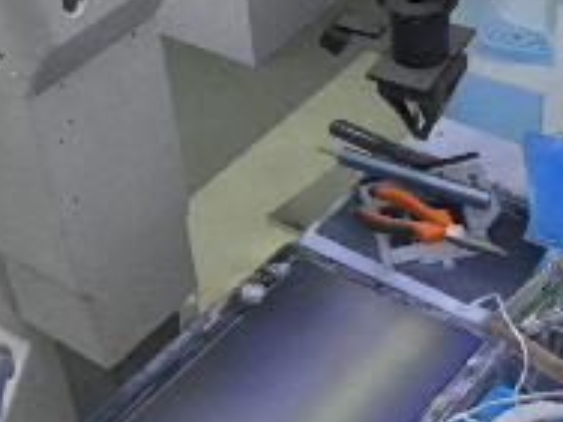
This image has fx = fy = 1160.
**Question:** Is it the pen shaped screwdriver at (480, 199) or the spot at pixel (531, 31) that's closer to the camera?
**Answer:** pen shaped screwdriver at (480, 199)

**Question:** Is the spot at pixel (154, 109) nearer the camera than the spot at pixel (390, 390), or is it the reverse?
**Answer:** spot at pixel (390, 390)

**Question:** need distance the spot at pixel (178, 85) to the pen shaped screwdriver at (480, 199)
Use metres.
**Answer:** 1.74

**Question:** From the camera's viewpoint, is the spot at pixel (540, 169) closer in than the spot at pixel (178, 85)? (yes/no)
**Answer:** yes

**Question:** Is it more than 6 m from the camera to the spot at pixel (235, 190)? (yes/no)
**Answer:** no

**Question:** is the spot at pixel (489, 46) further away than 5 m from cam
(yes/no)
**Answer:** no

